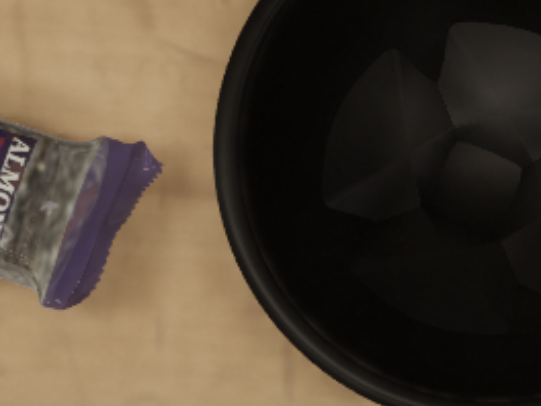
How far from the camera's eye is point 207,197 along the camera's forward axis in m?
0.593

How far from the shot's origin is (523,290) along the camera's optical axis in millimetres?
573

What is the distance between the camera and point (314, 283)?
0.554 m

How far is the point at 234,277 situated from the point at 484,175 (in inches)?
2.61

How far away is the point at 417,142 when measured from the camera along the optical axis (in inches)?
22.79

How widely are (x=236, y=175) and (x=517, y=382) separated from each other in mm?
80

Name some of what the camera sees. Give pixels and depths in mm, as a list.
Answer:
- purple snack bar (19,230): 574 mm

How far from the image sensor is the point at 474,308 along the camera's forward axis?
0.567m

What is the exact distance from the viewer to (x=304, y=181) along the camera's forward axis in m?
0.566

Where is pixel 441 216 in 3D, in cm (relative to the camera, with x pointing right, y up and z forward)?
(4.2, -0.3, 58.2)

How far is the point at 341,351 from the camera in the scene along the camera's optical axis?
0.526 m

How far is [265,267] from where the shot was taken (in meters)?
0.528

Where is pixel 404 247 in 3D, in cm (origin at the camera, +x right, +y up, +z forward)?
(3.2, -1.1, 57.4)
